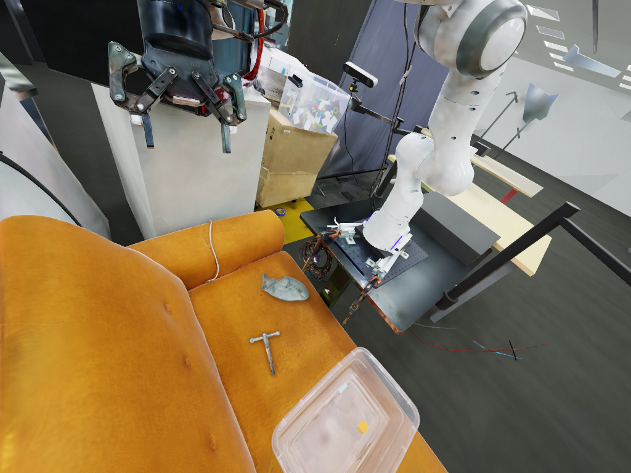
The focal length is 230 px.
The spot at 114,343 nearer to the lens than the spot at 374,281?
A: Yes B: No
A

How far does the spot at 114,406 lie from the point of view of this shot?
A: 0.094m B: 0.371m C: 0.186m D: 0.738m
B

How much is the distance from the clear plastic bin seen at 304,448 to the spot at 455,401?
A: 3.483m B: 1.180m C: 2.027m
B

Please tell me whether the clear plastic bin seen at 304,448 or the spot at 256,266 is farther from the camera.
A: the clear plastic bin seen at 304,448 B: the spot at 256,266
B

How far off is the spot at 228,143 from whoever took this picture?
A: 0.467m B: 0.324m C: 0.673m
B

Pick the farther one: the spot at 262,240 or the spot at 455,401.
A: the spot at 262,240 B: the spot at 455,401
B

